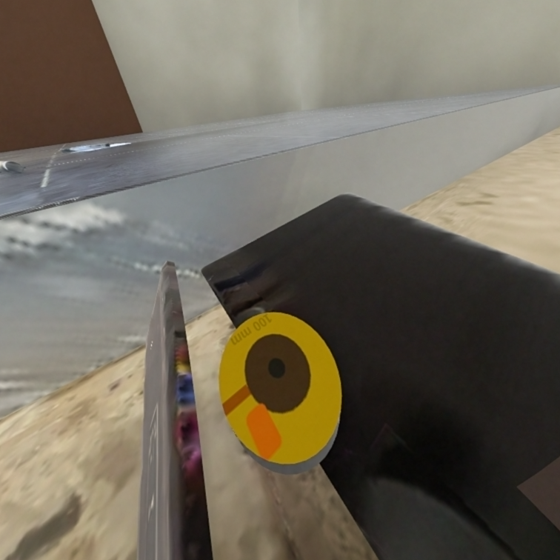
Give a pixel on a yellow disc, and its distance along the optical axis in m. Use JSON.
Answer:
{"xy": [287, 414], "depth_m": 0.094}

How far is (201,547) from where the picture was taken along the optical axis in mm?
61

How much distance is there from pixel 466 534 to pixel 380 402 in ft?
0.15

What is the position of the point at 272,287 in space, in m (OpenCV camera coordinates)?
(-0.005, 0.006, 0.177)

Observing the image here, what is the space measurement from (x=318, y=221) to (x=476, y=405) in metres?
0.19

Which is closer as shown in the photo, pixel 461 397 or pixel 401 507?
pixel 401 507

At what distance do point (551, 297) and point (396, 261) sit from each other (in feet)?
0.31

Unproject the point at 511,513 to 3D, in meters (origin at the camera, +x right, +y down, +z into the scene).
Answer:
(0.082, 0.083, 0.081)

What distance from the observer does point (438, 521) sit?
8.1 cm

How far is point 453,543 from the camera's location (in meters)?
0.08

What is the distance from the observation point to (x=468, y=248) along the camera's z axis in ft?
0.63

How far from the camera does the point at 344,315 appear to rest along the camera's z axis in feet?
0.50

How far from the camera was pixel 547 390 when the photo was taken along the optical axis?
109mm

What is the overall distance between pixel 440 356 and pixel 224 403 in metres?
0.12

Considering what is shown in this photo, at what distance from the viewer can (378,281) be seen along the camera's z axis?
0.564 ft

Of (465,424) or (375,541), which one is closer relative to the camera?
(375,541)

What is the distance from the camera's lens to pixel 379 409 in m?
0.11
